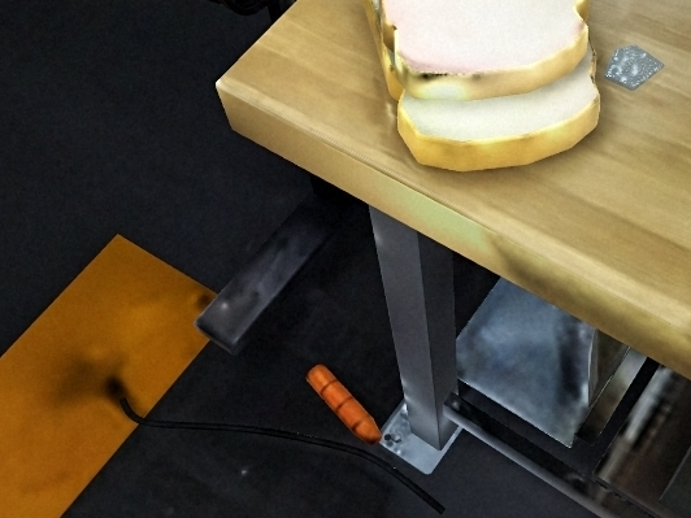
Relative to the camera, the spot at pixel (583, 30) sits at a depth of 0.40m.
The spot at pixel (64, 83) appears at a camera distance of 1.52m.
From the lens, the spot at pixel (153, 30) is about 1.57m away.
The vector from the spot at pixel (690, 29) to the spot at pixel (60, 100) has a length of 1.28m.
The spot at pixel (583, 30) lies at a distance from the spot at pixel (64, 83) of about 1.31m.
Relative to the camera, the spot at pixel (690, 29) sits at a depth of 0.44m.
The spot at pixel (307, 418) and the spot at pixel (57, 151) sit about 0.67m from each other.
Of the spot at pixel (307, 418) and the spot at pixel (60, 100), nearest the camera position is the spot at pixel (307, 418).
